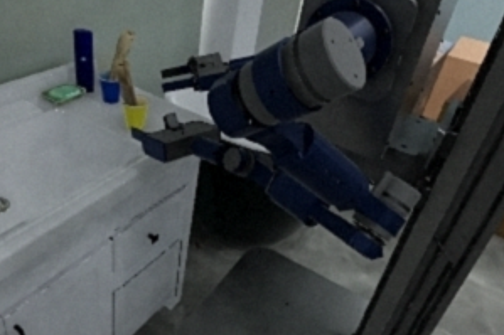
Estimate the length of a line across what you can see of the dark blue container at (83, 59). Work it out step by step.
Actual span ≈ 17.7 cm
Endpoints: (82, 28), (85, 89)
Span in the image = √((85 - 82)² + (89 - 28)²) = 61 px
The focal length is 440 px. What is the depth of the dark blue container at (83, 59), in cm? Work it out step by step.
Distance = focal length × actual span / span in the image = 440 × 17.7 / 61 = 127.7 cm
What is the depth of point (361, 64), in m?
0.432
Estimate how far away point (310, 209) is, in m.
0.717
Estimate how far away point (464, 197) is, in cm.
74.3
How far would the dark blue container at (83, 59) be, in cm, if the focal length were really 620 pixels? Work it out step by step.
Distance = focal length × actual span / span in the image = 620 × 17.7 / 61 = 179.9 cm
